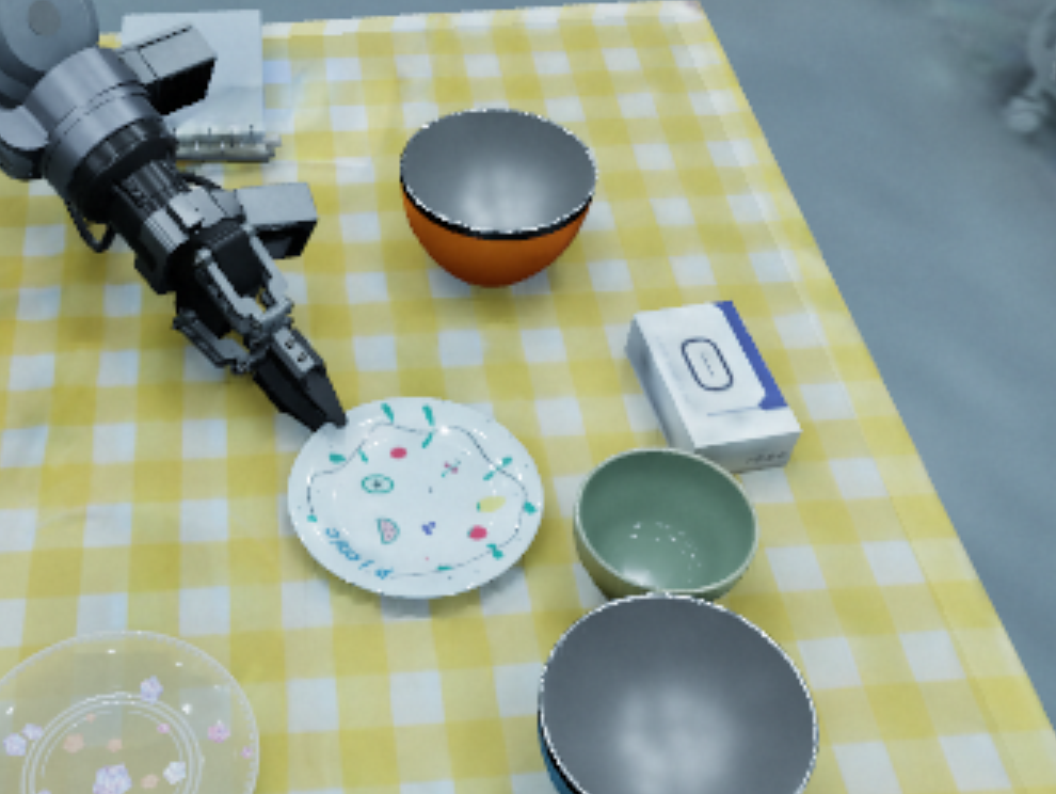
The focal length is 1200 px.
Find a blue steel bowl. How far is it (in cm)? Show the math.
Pixel: (616, 696)
Opposite edges: (537, 726), (818, 726)
Size in pixels = 818 - 537 = 281 px
Physical size ≈ 12.5 cm
Depth = focal length * physical size / size in pixels = 1200 * 12.5 / 281 = 53.4 cm
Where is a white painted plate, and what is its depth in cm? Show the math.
Pixel: (385, 513)
Opposite edges: (288, 497), (543, 497)
Size in pixels = 543 - 288 = 255 px
Physical size ≈ 14.1 cm
Depth = focal length * physical size / size in pixels = 1200 * 14.1 / 255 = 66.4 cm
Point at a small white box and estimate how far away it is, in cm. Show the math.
Pixel: (715, 360)
Opposite edges: (666, 311), (752, 470)
Size in pixels = sqrt((752 - 666)^2 + (470 - 311)^2) = 181 px
Physical size ≈ 11.2 cm
Depth = focal length * physical size / size in pixels = 1200 * 11.2 / 181 = 74.3 cm
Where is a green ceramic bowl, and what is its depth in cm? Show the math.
Pixel: (635, 520)
Opposite edges: (573, 525), (758, 525)
Size in pixels = 758 - 573 = 185 px
Physical size ≈ 9.7 cm
Depth = focal length * physical size / size in pixels = 1200 * 9.7 / 185 = 62.9 cm
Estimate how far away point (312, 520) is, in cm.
65.7
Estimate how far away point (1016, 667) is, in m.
0.625
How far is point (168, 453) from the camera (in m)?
0.698
